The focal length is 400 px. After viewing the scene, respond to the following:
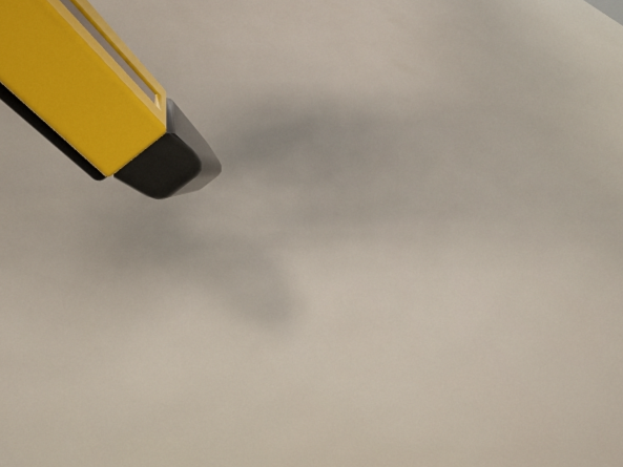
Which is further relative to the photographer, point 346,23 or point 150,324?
point 346,23

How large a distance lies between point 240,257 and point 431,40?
0.223m

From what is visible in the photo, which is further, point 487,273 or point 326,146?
point 326,146

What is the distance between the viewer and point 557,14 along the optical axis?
35.9 centimetres

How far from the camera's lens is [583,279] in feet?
0.539

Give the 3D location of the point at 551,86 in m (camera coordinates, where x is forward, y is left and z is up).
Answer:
(0.266, -0.160, 0.099)

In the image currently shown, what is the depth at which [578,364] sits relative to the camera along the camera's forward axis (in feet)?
0.458

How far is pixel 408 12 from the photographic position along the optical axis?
0.292m

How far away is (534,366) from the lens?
13.5 cm

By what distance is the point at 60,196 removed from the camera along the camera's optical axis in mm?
135

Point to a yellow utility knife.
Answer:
(59, 39)

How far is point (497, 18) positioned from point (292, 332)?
327mm

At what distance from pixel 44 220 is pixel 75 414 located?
0.064m

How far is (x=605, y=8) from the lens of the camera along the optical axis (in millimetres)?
971

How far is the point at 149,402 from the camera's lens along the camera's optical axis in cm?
10.5

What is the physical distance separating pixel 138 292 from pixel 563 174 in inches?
8.16

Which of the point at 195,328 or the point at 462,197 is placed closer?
the point at 195,328

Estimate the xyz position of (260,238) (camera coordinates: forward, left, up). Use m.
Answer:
(0.143, 0.019, -0.001)
